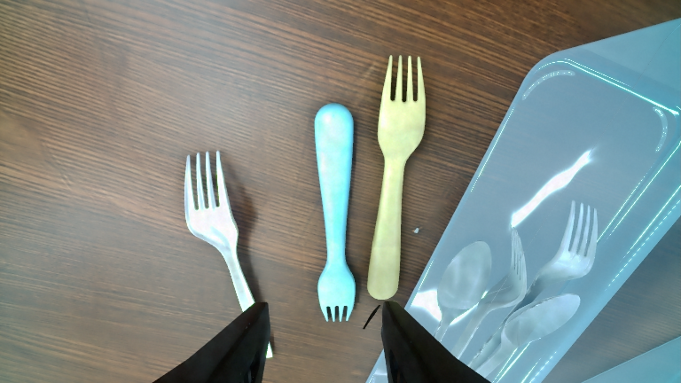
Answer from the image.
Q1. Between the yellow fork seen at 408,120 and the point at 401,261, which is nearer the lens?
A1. The yellow fork seen at 408,120.

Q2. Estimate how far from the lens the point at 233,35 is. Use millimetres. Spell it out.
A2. One hundred thirty-eight millimetres.

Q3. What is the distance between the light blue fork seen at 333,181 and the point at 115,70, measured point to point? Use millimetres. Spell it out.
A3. One hundred thirty-one millimetres.

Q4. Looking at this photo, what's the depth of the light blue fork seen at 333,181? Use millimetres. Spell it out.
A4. One hundred fifty-nine millimetres.

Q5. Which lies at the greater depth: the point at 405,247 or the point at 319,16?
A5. The point at 405,247.

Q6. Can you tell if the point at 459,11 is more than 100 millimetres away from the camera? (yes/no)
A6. Yes.

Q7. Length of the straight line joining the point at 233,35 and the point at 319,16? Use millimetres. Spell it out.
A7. Forty-six millimetres.

